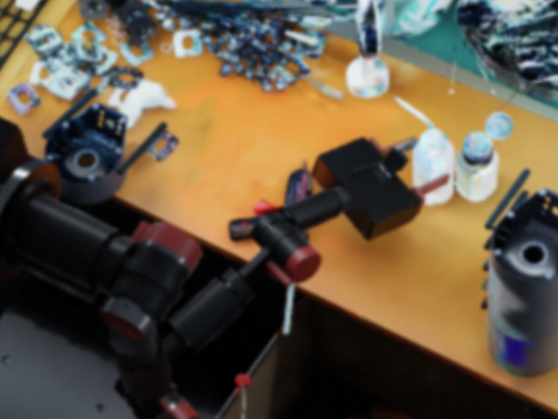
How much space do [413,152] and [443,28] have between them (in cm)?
33.5

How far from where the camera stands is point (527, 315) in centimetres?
295.3

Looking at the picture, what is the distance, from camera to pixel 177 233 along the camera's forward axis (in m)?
2.71

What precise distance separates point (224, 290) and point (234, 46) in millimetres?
561

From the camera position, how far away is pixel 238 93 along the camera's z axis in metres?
3.39

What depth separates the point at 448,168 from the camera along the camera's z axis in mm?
3191

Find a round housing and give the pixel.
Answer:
(109, 152)

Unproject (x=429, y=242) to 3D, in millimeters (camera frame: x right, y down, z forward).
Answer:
(225, 50, 3245)

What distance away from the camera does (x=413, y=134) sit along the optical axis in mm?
3338

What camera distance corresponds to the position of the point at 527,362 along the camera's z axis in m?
3.08

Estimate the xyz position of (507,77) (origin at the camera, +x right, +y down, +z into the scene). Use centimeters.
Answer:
(35.7, -20.5, 338.3)

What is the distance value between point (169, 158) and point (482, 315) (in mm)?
546

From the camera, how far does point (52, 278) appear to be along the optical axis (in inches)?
109.46

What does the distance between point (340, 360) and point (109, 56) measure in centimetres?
61.8

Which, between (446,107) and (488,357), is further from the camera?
(446,107)

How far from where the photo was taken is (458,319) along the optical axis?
125.20 inches
